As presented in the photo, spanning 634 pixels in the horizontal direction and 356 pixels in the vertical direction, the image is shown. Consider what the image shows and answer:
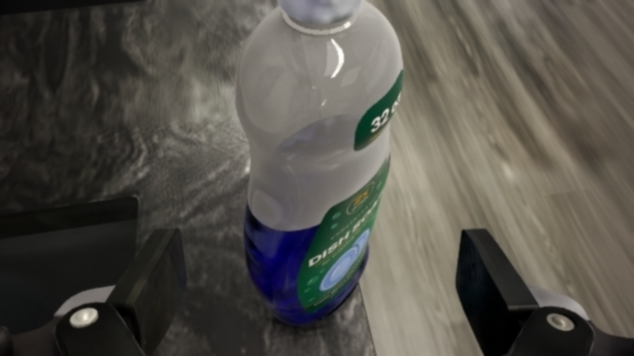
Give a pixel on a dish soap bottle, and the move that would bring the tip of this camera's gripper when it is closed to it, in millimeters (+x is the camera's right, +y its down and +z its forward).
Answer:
[303,77], offset (-6, -53, -1)

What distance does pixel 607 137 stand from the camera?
156.5cm

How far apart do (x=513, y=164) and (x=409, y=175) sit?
36.2 cm

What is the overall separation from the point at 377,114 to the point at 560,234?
1402 mm

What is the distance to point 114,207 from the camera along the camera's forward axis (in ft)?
1.349

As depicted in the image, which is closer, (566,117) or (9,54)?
(9,54)

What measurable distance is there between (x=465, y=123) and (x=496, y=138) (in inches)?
4.86

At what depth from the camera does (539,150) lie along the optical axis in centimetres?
153.3

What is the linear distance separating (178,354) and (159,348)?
0.015 m

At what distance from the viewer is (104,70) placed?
0.495 meters

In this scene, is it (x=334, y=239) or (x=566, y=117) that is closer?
(x=334, y=239)

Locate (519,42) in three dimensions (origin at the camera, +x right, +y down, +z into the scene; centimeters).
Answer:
(85.4, -57.4, 185.6)

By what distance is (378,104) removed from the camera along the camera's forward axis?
0.537 feet

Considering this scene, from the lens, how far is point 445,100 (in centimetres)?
166.8

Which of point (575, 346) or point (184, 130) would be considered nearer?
point (575, 346)

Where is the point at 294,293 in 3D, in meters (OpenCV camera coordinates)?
(-0.014, 0.070, 0.269)

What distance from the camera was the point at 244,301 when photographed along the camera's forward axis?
348 millimetres

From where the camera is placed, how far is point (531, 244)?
133.3 cm
